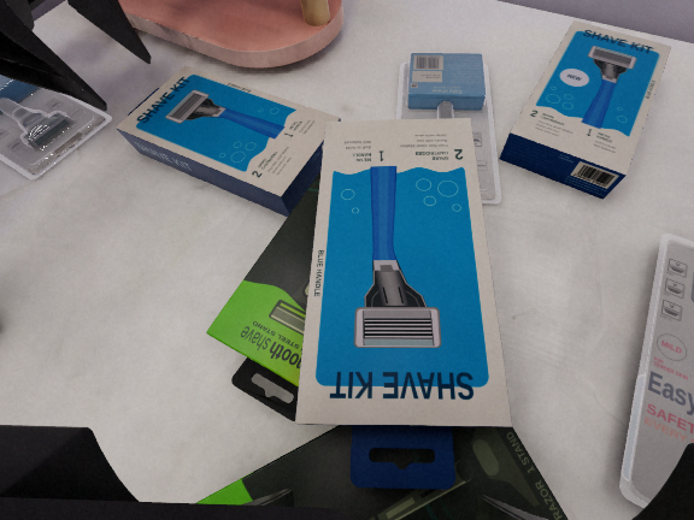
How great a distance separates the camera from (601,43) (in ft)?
1.049

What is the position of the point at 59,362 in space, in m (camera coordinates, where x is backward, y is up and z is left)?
(-0.284, -0.079, 0.217)

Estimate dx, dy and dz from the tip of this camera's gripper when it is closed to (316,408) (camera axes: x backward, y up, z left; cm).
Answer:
(-2.7, 2.7, 2.9)

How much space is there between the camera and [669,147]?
29.7cm

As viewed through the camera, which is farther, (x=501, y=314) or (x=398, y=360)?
(x=501, y=314)

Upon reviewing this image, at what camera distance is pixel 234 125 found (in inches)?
12.84

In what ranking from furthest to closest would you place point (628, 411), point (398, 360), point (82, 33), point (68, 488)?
1. point (82, 33)
2. point (628, 411)
3. point (398, 360)
4. point (68, 488)

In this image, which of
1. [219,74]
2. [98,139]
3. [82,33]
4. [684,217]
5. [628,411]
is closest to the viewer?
[628,411]

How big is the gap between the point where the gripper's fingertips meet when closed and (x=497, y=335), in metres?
0.089

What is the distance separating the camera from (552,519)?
0.154m

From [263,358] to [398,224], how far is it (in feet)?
0.374

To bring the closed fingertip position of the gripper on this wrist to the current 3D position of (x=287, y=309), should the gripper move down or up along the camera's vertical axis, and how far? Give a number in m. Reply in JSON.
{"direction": "up", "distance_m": 0.066}

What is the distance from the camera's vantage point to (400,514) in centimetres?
16.4

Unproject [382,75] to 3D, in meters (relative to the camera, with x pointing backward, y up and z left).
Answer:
(-0.388, 0.215, -0.045)

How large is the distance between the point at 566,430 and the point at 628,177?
23.8 centimetres

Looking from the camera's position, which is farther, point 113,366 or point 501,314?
point 113,366

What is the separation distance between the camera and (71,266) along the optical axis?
32.2cm

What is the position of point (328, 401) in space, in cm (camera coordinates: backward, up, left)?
(-16.1, -6.7, 0.7)

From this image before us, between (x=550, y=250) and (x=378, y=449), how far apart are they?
21.0 centimetres

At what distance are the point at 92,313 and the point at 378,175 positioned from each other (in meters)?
0.262

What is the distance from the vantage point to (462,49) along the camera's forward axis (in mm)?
393

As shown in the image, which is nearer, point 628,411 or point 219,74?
point 628,411

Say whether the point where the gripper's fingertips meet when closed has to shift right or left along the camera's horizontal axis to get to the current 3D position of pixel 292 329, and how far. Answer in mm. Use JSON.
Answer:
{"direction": "left", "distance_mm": 48}

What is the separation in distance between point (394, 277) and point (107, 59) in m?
0.497

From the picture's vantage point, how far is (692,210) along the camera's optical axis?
26.6cm

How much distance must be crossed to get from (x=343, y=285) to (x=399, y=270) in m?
0.031

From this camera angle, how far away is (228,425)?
245mm
